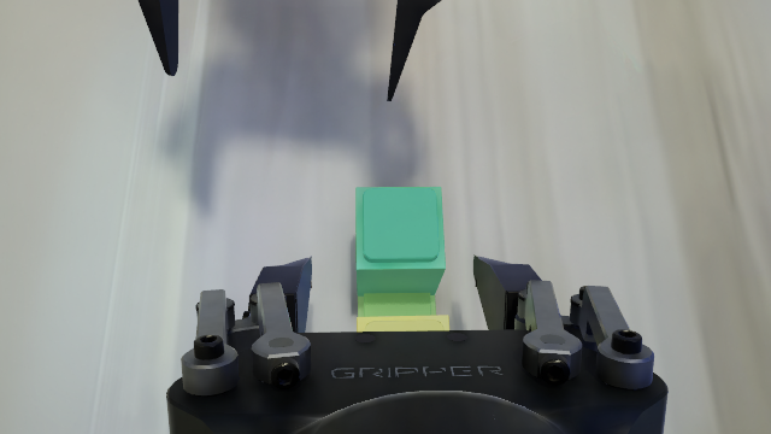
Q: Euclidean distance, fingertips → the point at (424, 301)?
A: about 3.2 centimetres
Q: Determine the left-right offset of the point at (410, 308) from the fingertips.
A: 0.8 centimetres right
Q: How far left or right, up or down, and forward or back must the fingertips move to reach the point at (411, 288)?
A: 0.8 centimetres right, then 1.6 centimetres down, then 1.3 centimetres forward
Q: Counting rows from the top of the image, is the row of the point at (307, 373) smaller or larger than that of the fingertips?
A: larger
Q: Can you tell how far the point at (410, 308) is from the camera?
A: about 25.8 centimetres
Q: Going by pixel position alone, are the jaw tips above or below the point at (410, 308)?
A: above
